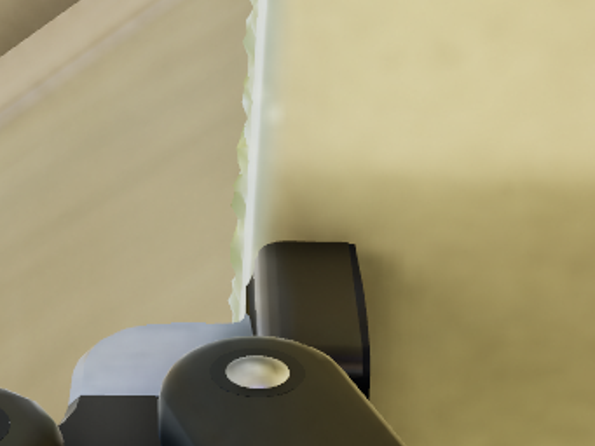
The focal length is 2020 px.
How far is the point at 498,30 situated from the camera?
0.137 meters

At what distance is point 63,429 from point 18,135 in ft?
0.509

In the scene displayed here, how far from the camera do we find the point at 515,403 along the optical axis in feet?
0.516

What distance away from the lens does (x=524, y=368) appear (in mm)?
155

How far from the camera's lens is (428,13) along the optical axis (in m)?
0.136

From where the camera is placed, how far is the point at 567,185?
0.145m

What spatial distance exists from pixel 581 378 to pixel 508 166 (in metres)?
0.021

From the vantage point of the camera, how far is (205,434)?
0.384 ft

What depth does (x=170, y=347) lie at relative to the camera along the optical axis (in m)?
0.138

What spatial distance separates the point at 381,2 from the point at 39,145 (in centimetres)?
15.1

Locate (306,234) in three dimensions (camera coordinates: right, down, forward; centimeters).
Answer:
(0.1, 0.1, 14.7)

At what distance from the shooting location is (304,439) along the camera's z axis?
0.381 feet

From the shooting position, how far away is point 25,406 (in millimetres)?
120

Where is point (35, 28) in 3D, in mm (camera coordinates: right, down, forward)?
(-41, -30, 311)

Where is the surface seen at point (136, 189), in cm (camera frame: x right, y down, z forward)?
(-2.3, -0.5, 28.5)
